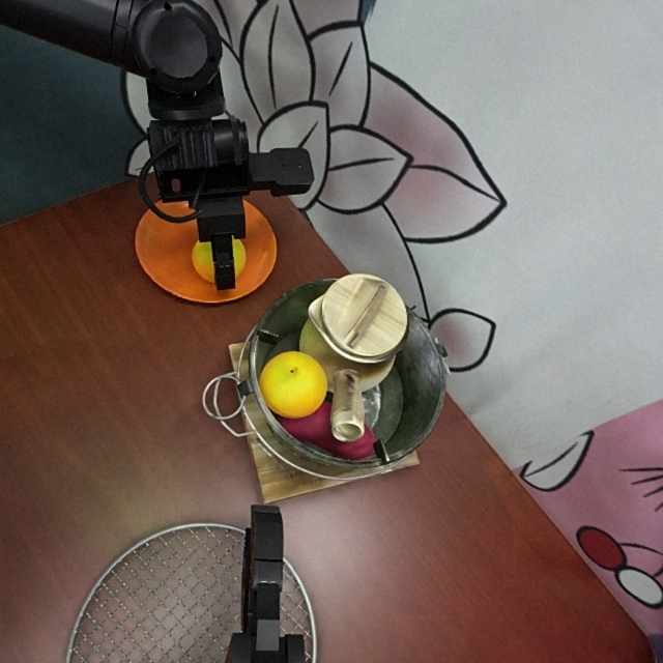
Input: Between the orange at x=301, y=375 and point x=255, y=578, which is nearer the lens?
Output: Point x=255, y=578
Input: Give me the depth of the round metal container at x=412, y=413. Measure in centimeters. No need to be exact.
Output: Around 67cm
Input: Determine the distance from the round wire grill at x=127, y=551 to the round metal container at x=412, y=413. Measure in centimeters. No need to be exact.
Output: Around 36cm
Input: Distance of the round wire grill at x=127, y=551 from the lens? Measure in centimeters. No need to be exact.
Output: Around 61cm
